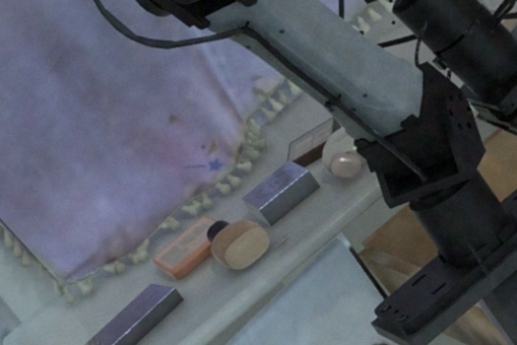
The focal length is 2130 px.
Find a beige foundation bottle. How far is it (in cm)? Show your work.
Location: (236, 248)
Edges: (221, 263), (259, 224)
Size in the image = sqrt((259 - 221)^2 + (263 - 224)^2) = 54 px
Actual size: about 5.3 cm
Distance from the camera = focal length * actual size / size in the image = 2130 * 5.3 / 54 = 209.1 cm
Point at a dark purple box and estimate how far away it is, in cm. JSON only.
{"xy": [149, 307], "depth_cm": 209.3}
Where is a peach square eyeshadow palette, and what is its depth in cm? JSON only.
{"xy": [169, 258], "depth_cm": 217.5}
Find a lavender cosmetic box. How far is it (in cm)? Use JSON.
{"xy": [269, 201], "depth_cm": 210.4}
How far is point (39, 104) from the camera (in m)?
2.244
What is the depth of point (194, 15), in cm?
157.1
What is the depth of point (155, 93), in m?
2.261
